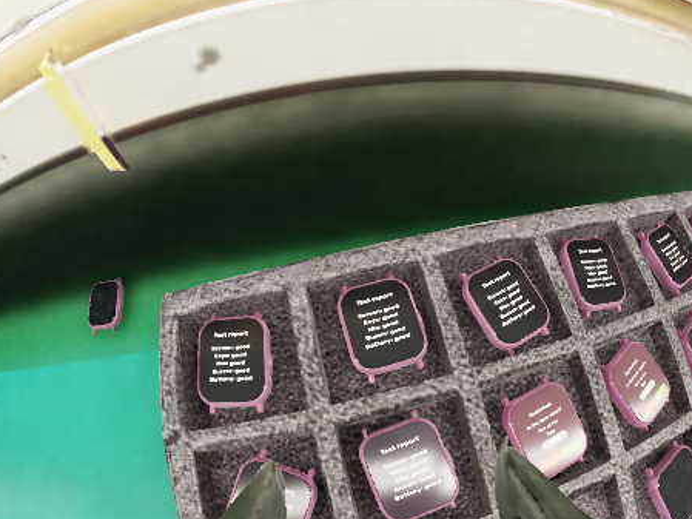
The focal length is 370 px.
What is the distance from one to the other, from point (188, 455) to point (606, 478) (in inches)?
8.07

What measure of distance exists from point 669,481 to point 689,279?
135 mm

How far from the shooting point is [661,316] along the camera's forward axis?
0.163 m

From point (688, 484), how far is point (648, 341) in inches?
3.71

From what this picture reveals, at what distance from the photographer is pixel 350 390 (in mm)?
176

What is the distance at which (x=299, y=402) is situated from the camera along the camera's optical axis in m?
0.174

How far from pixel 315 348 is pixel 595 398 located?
0.473ft

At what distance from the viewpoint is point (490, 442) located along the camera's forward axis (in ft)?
0.471

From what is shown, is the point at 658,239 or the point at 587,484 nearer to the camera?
the point at 587,484

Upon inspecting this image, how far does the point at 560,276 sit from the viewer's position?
7.08 inches

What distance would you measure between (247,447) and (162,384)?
0.053 meters

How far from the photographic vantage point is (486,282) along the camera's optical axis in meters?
0.181

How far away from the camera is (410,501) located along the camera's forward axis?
135 millimetres

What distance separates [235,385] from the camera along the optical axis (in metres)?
0.163

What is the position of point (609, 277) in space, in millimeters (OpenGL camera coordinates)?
(152, -8, -177)

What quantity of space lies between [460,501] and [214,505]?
12.0 cm

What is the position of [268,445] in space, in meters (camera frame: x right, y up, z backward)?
(-0.040, -0.090, -0.164)

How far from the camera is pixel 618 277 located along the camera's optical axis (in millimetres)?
177

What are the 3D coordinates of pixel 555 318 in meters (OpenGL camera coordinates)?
(0.115, -0.031, -0.180)

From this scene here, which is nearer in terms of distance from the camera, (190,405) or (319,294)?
(190,405)

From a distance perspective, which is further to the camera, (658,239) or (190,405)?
(658,239)
